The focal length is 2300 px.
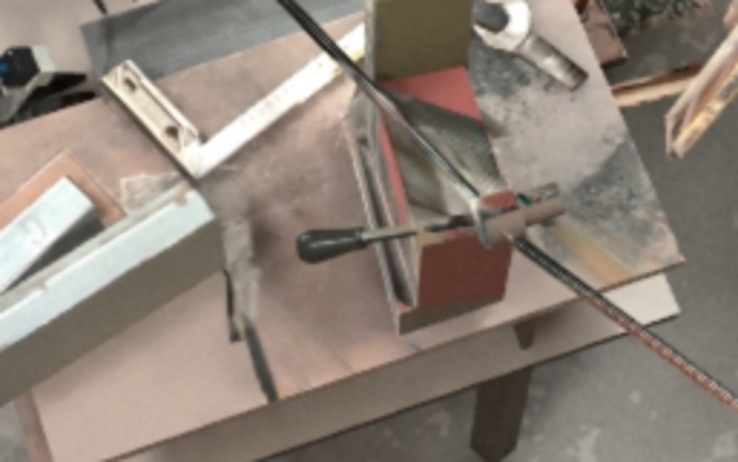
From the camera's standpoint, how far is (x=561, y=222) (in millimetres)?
2090

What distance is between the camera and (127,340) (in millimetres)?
2053

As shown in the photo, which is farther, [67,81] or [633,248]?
[67,81]

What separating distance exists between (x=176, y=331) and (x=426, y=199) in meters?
0.32

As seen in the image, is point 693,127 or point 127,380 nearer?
point 127,380

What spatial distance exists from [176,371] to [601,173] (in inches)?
16.83

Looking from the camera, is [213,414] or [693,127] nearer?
[213,414]

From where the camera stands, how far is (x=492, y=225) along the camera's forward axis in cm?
179.2

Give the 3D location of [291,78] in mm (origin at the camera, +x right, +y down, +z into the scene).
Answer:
(-71, -140, 2116)

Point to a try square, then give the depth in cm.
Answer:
[176, 133], 210.4 cm

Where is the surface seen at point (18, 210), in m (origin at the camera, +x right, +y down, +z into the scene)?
(-0.318, -0.018, 2.089)

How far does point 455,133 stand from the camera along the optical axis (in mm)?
1866

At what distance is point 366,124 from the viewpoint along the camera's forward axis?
2030 mm

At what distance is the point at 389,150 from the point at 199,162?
266mm

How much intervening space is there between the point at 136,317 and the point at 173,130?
18.3cm

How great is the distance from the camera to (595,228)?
2088 mm

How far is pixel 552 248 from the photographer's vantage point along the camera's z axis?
2082 millimetres

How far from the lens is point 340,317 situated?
2059 mm
